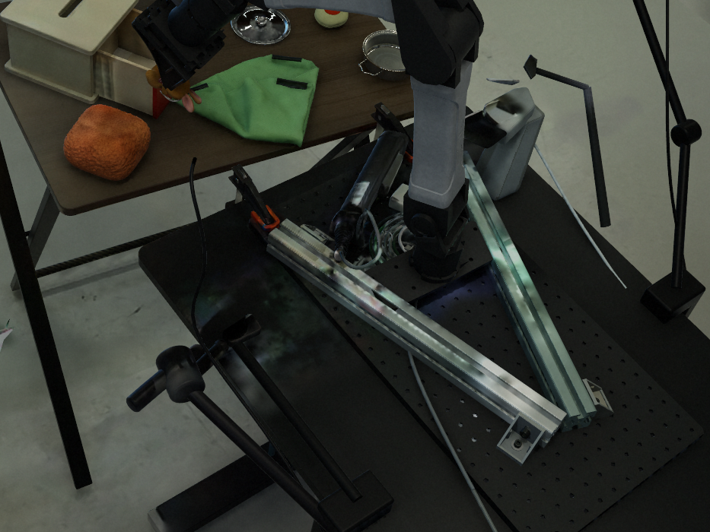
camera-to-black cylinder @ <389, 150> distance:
1.66 m
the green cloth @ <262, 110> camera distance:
1.74 m
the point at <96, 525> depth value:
2.08 m
